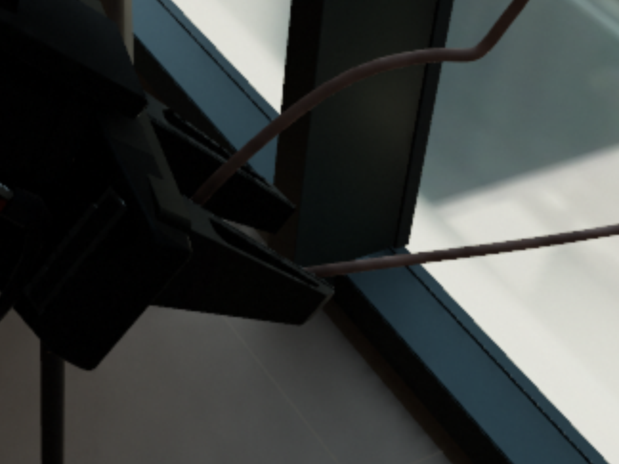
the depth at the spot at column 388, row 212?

approximately 1.70 metres

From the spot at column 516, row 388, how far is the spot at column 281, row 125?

approximately 1.25 metres

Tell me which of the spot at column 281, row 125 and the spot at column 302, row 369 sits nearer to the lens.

the spot at column 281, row 125

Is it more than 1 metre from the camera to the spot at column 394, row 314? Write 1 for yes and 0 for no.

1

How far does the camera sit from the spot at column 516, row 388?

approximately 1.57 metres

